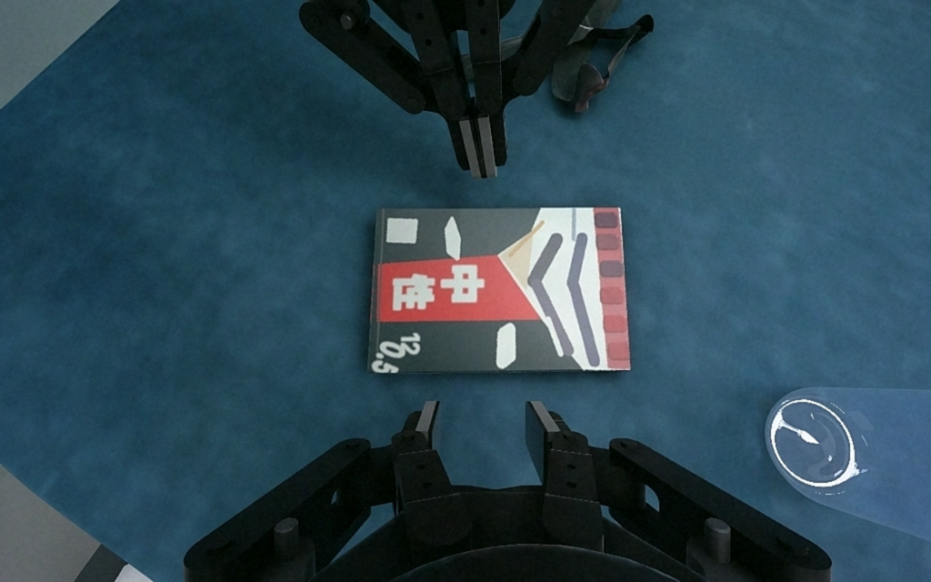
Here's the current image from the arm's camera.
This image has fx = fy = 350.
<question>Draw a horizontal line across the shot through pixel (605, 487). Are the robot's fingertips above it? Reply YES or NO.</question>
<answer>YES</answer>
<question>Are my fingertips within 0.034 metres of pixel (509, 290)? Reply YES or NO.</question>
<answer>NO</answer>
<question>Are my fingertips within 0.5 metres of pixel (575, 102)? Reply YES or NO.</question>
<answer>YES</answer>
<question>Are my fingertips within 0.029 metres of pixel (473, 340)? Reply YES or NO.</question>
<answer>NO</answer>
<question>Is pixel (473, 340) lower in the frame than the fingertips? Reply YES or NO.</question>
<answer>NO</answer>
